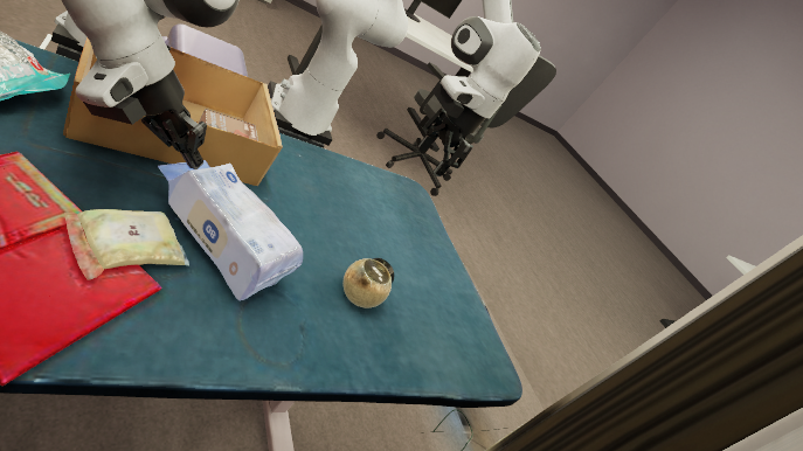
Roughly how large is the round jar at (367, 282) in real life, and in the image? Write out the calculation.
True size ≈ 9.2 cm
Opposite edges: (350, 300), (384, 266)
Size in pixels = √((384 - 350)² + (300 - 266)²) = 48 px
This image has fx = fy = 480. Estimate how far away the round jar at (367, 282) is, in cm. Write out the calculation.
Depth = focal length · true size / size in pixels = 480 · 9.2 / 48 = 92.0 cm
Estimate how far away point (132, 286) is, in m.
0.681
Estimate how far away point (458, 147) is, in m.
1.001
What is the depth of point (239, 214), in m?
0.767
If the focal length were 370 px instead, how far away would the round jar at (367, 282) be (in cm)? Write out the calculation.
Depth = focal length · true size / size in pixels = 370 · 9.2 / 48 = 70.9 cm
